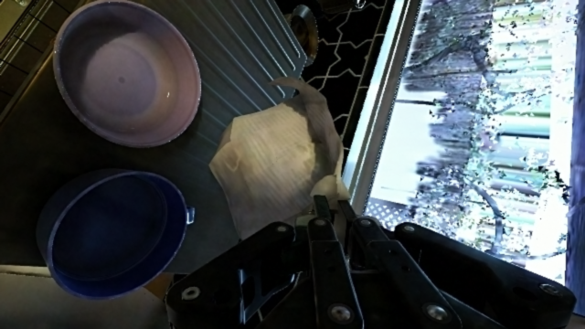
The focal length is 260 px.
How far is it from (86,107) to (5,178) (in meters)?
0.075

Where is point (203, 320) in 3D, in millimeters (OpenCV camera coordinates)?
(-25, 45, 75)

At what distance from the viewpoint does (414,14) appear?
698 mm

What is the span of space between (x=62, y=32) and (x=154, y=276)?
0.679 ft

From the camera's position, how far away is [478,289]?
4.20 inches

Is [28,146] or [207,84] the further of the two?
[207,84]

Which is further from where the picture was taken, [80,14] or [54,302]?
[54,302]

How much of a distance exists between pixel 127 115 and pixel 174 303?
0.751 feet

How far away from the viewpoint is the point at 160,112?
0.892ft

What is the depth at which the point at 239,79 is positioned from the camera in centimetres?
36.8

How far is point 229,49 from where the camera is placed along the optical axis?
1.135 feet

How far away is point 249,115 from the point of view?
0.327 meters

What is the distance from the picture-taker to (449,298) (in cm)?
8.4

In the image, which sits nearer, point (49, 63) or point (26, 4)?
point (49, 63)

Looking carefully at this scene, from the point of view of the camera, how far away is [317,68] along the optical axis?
685 millimetres

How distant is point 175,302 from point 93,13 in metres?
0.226

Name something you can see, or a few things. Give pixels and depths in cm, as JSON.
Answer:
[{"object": "blue bowl", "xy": [138, 236], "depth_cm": 25.7}, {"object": "pink bowl", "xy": [110, 76], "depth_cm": 23.3}, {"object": "white cloth", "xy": [286, 132], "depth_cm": 27.6}]

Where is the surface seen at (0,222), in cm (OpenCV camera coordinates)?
(-21.5, 4.3, 19.3)
